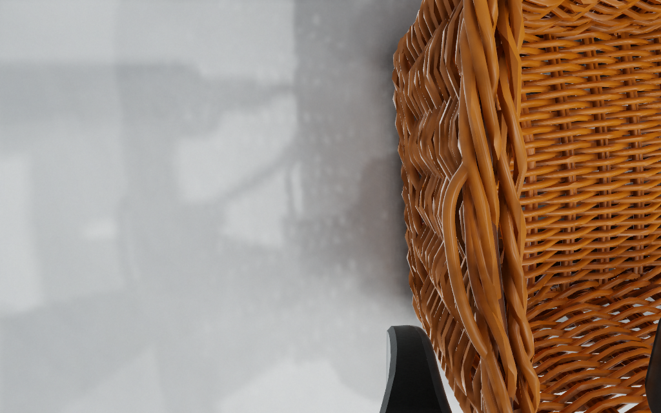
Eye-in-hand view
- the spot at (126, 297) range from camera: 7.7 inches
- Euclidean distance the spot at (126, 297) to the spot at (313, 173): 3.2 inches
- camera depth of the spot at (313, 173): 8.7 inches
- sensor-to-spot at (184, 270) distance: 8.0 inches
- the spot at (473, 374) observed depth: 6.7 inches
